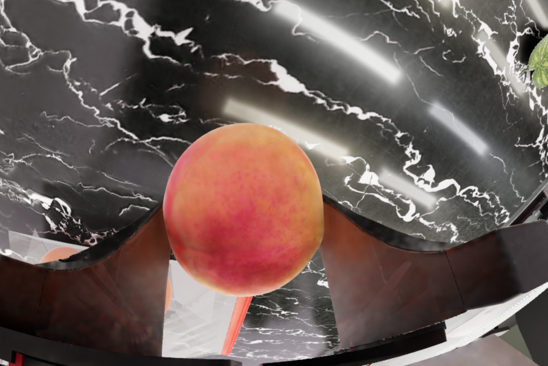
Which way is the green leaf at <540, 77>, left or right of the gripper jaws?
right
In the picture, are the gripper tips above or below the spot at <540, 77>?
below
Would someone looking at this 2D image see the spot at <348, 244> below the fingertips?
yes
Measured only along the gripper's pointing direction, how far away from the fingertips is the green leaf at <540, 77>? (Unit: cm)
~6.8cm
